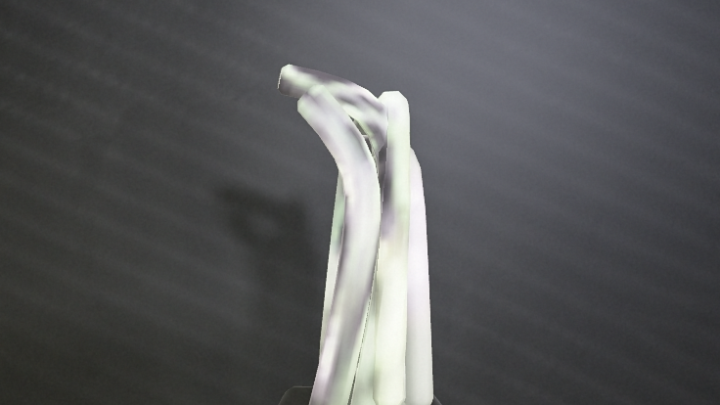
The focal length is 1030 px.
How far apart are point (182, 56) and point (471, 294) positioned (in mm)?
65

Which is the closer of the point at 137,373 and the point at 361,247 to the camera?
the point at 361,247

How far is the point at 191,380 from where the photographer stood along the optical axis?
0.18m

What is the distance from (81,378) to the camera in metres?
0.18

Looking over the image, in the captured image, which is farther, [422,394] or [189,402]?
[189,402]

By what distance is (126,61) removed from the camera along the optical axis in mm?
178

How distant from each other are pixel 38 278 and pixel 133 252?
0.056ft

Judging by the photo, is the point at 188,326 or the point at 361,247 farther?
the point at 188,326

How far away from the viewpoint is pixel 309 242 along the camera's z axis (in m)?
0.18

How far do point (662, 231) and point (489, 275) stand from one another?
0.03 meters

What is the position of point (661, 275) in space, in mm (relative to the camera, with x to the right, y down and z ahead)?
(53, 13, 183)

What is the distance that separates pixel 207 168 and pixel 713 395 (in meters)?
0.10

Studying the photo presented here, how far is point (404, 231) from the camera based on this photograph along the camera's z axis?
110mm

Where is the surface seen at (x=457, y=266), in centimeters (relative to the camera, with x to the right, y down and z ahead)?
(1.7, 1.1, 18.1)

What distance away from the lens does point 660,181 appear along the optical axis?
0.18m

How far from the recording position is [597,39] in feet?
0.60

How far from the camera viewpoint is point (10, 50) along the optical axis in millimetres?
177

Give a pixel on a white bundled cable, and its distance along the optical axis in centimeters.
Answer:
(356, 402), 11.3 centimeters
